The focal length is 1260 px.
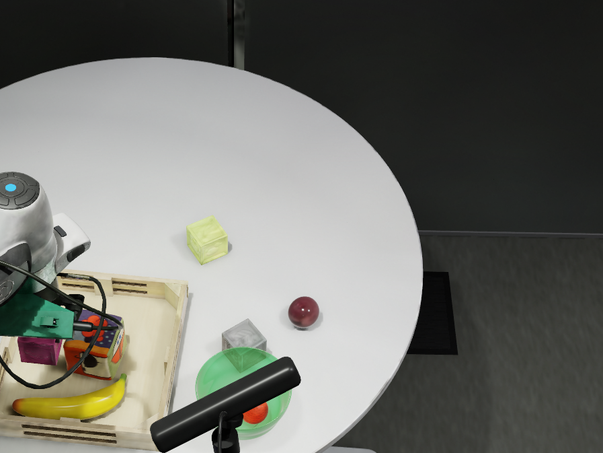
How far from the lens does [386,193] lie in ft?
7.708

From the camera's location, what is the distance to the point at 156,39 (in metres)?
2.703

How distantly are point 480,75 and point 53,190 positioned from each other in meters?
1.028

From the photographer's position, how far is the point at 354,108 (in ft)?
9.484

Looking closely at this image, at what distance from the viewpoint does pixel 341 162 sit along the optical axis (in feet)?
7.855

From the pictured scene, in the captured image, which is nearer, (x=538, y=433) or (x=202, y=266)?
(x=202, y=266)

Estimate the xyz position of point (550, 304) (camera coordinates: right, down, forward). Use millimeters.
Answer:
(621, 194, 3131)

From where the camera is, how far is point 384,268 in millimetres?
2236

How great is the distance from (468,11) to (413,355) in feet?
2.760

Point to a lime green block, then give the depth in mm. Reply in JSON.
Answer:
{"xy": [213, 245], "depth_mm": 2203}

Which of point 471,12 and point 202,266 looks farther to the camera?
point 471,12

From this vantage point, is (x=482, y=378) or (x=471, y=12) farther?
(x=482, y=378)

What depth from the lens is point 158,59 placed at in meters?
2.552

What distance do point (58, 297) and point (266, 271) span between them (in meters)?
0.546

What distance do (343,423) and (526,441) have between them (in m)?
0.974

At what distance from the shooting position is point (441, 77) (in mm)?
2818

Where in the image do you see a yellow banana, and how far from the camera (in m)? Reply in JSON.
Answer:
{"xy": [42, 406], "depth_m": 1.978}

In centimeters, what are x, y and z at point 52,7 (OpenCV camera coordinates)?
(-52.0, -45.8, 263.9)

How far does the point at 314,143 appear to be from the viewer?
7.948ft
